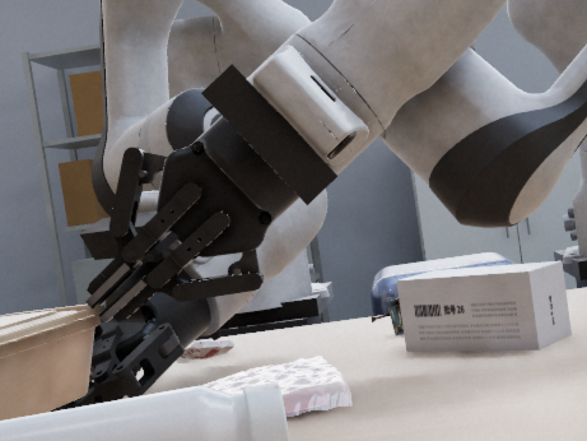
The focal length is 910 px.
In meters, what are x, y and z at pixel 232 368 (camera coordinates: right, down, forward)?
(-0.056, 0.135, 0.834)

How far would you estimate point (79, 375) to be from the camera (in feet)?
2.010

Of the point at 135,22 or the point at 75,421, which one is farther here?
the point at 135,22

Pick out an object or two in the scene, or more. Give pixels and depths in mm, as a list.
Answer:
- white box (462, 309): 738 mm

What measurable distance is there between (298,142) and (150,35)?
39.7 cm

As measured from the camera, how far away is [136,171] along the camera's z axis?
605 millimetres

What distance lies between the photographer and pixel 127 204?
1.986 ft

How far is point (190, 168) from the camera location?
606 mm

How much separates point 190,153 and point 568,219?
29.77 inches

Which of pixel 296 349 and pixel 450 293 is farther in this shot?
pixel 296 349

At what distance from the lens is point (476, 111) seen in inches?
24.40

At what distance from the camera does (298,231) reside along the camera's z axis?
0.803 m

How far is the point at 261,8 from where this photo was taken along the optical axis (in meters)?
1.142

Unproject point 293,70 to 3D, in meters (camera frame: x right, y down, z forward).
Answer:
(0.000, -0.087, 0.533)

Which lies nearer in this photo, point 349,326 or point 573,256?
point 349,326

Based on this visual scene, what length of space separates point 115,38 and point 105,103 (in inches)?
2.42

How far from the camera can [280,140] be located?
538mm

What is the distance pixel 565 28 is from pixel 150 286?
703 millimetres
